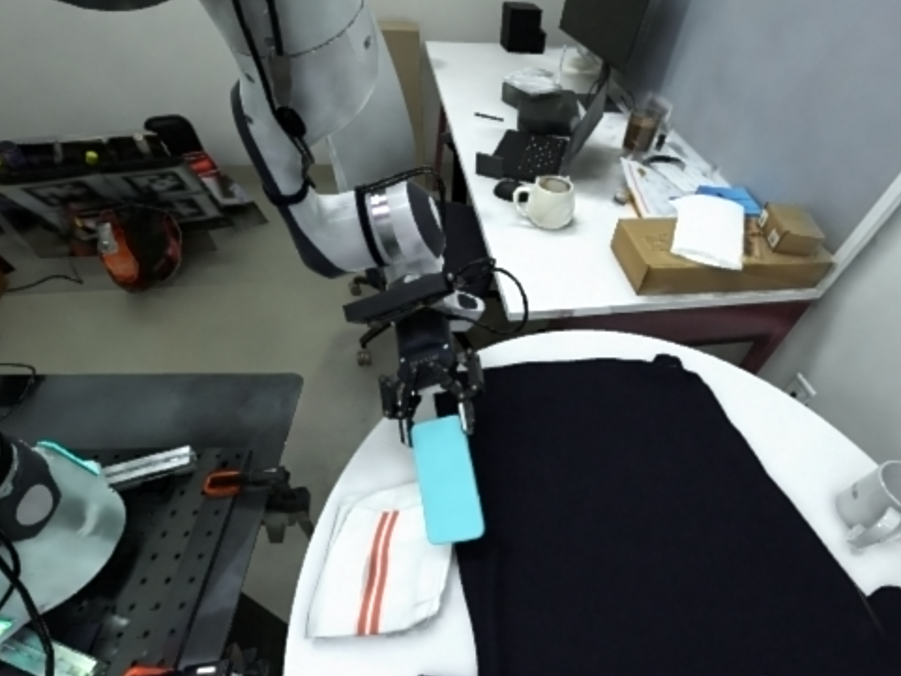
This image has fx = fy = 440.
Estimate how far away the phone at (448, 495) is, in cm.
50.8
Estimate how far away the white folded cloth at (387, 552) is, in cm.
52.3
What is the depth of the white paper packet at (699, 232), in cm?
100.1
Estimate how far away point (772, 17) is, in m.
1.091
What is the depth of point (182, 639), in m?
0.462
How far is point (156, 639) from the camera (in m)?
0.460
